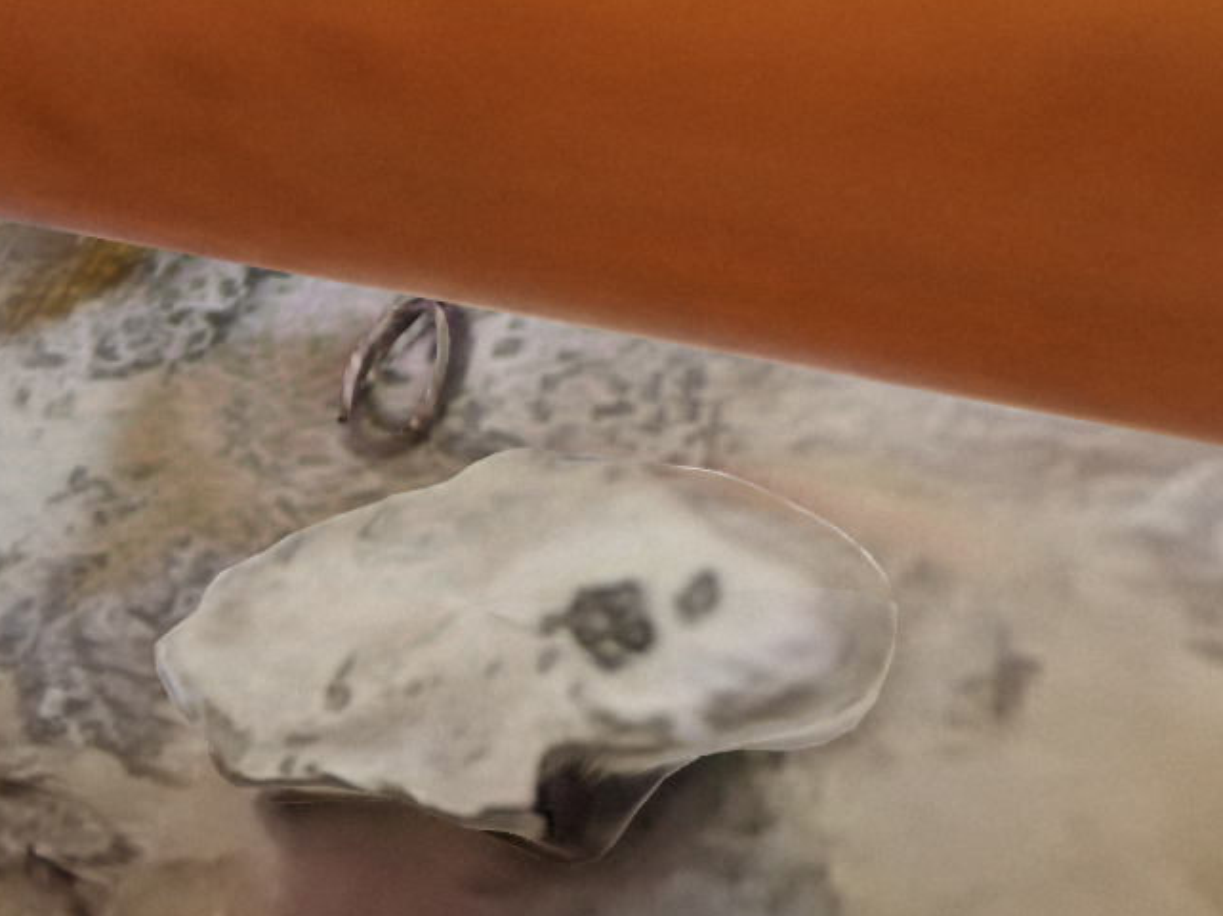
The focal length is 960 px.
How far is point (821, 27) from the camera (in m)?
0.09
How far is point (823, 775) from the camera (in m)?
0.32
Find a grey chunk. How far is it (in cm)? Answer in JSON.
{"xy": [363, 672], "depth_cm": 29.5}
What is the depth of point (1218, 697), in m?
0.30
